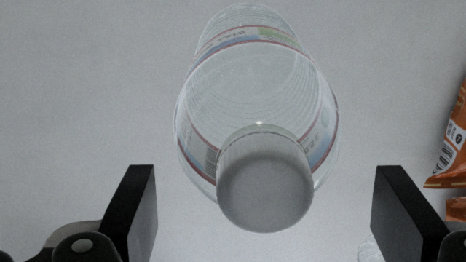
Question: What distance is the water bottle near <224, 84> from the camera at? Tell me briefly.
Answer: Roughly 158 mm from the viewpoint.

Question: From the fingertips, how far forward (along the gripper axis) is pixel <72, 6>? Tell me briefly.
Answer: Pixel <72, 6>: 170 mm.

Question: If the gripper were to line up with pixel <356, 211>, would it shift left or right? Tell me briefly.
Answer: That's right.

Question: Can you confirm the jaws are lined up with the water bottle near <224, 84> to within 17 mm?
Answer: nope

Question: How much should the hand move in the plane at right angles to the fingers to point right at pixel <220, 240>? Tell me briefly.
Answer: Jog 21 mm to the left and 195 mm down.

Question: Pixel <220, 240>: how far in front of the fingers, along the direction the hand points? Tell me briefly.
Answer: 254 mm from the fingertips.

